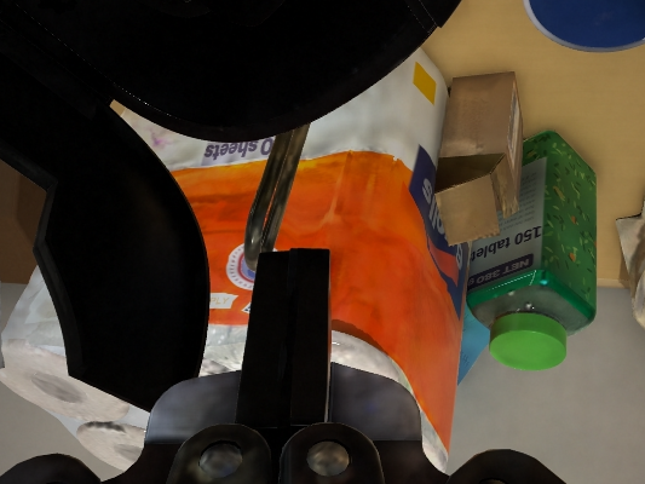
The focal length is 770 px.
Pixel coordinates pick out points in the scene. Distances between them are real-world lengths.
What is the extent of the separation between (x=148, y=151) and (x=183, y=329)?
76mm

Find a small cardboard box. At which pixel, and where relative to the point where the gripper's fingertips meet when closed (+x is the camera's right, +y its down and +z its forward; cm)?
[472,167], offset (11.3, -6.3, 42.4)

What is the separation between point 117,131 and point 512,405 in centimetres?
58.1

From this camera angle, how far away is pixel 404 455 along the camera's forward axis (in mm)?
96

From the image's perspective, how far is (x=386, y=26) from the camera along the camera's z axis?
0.258 m

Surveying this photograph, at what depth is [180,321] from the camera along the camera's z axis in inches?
9.78

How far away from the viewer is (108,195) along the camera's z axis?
10.16 inches

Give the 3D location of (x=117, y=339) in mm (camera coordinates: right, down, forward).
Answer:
(-58, 28, 221)

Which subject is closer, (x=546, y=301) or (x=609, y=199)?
(x=546, y=301)

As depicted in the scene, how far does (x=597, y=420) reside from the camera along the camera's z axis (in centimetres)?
73.6

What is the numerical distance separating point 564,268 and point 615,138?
5.68 inches

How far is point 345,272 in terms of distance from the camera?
0.483m

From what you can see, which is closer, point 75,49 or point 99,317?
point 99,317

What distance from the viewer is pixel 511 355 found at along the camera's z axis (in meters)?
0.599

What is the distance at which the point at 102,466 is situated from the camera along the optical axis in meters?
0.812

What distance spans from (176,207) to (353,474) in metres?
0.211

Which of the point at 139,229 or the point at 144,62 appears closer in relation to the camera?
the point at 139,229

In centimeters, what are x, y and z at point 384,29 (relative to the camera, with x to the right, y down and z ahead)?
(2.1, -7.1, 25.8)
